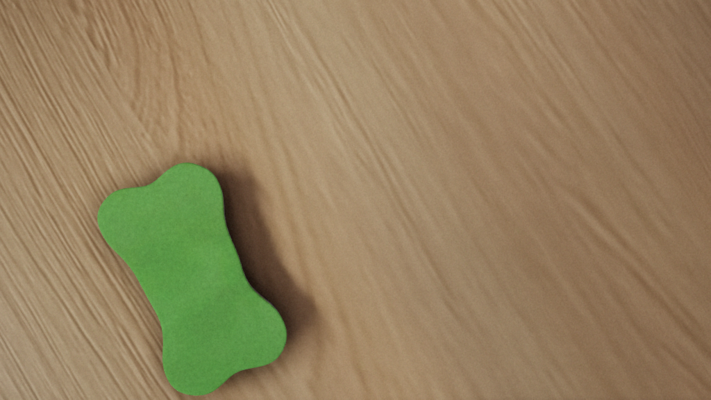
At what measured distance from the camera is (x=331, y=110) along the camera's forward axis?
237 millimetres

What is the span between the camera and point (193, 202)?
207 millimetres

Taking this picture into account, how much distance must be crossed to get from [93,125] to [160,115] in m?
0.022

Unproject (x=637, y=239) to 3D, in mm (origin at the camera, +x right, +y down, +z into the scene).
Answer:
(109, 15, 253)

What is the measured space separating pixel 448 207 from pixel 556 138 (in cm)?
5.1

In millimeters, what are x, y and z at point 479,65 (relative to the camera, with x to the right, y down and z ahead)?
(47, -51, 249)

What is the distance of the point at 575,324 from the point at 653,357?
0.112 feet

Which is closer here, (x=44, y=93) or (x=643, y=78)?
(x=44, y=93)

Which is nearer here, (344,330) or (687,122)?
(344,330)

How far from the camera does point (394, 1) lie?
246 mm

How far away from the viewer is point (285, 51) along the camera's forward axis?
23.7 centimetres

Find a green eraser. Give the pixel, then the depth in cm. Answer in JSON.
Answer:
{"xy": [141, 226], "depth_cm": 20.4}

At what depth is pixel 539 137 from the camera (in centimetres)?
25.0

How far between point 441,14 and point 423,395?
142mm

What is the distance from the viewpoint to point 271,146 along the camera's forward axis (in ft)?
0.763

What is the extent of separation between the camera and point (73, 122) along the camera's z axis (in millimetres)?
222

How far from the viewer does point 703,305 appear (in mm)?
255
